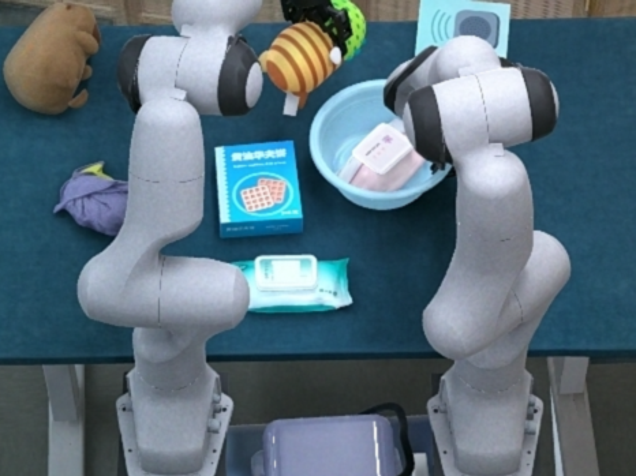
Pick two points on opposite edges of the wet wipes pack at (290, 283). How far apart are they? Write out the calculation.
Physical span ≈ 9.5 cm
Endpoints: (290, 255), (290, 312)
Apparent span = 312 - 255 = 57 px
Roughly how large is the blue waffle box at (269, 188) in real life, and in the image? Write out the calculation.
Physical span ≈ 13.7 cm
Endpoints: (218, 192), (298, 186)
Apparent span = sqrt((298 - 218)^2 + (192 - 186)^2) = 80 px
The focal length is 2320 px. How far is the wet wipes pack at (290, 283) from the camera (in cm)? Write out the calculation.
Distance from the camera = focal length * physical span / apparent span = 2320 * 9.5 / 57 = 386.7 cm
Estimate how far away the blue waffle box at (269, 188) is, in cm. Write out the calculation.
Distance from the camera = focal length * physical span / apparent span = 2320 * 13.7 / 80 = 397.3 cm
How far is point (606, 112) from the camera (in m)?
4.108
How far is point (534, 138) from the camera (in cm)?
326.7
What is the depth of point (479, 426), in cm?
362.7
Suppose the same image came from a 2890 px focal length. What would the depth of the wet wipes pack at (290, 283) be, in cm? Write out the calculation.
Distance from the camera = focal length * physical span / apparent span = 2890 * 9.5 / 57 = 481.7 cm
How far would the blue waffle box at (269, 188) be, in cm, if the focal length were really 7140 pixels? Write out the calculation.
Distance from the camera = focal length * physical span / apparent span = 7140 * 13.7 / 80 = 1222.7 cm
